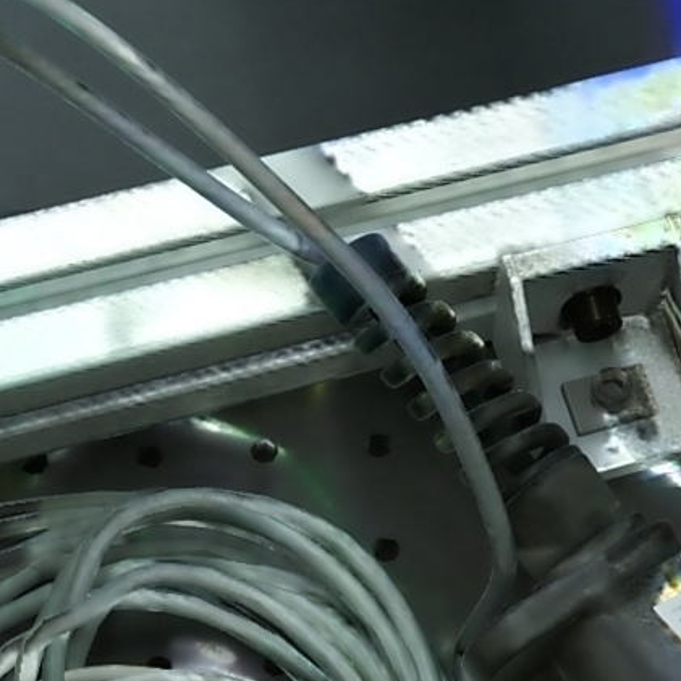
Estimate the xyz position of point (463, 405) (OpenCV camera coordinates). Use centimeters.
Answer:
(2.5, 1.3, 88.3)

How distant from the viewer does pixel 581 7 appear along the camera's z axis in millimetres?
999

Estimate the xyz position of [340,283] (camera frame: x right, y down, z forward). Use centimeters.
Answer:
(0.0, -1.2, 88.2)

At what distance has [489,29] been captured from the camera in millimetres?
996

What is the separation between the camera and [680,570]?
868mm

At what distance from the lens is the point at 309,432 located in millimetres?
933

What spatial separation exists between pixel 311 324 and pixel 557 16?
129mm

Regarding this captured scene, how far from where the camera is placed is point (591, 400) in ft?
3.028

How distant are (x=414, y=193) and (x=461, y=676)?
109 millimetres

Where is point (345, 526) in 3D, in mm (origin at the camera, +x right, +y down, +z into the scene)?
(1, 40, 923)

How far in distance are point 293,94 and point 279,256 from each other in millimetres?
90

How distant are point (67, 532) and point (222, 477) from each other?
37 millimetres

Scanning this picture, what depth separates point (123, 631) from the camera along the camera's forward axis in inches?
35.87

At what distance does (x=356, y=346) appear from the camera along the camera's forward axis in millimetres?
887

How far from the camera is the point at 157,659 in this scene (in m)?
0.910

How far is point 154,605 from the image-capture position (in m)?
0.899
